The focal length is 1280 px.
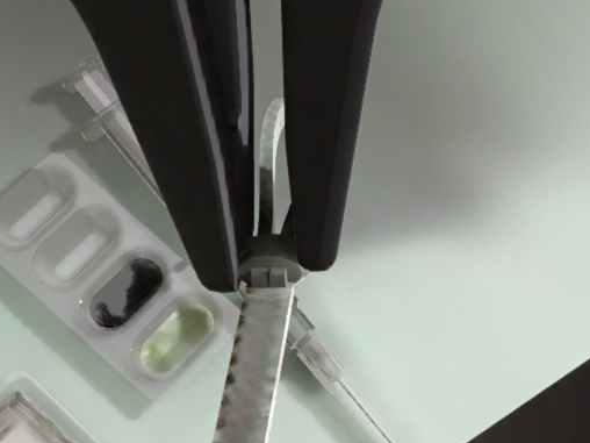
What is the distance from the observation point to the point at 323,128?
113 mm

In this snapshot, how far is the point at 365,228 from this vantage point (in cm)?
33.3

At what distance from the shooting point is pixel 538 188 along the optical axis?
1.111 feet

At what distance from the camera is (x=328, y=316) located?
0.324 metres

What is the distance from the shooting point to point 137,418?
31.4 centimetres

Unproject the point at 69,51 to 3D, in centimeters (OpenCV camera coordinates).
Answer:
(-6.0, -4.5, 34.8)

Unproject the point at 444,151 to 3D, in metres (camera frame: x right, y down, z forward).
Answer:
(0.040, -0.019, 0.342)

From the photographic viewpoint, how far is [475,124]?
345mm

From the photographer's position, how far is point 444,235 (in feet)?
1.093

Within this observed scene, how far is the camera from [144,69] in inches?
4.15
